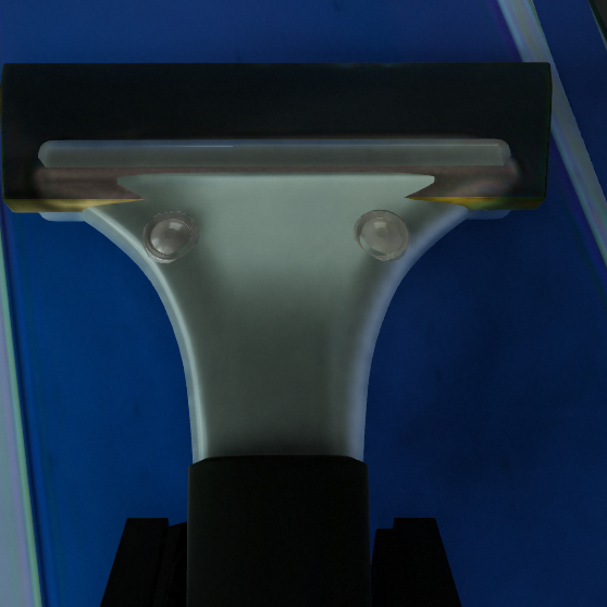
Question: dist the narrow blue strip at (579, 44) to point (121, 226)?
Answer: 13.9cm

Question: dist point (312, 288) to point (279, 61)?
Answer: 9.5cm

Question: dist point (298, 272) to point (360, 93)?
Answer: 5.2cm

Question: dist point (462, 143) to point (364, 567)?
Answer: 7.8cm

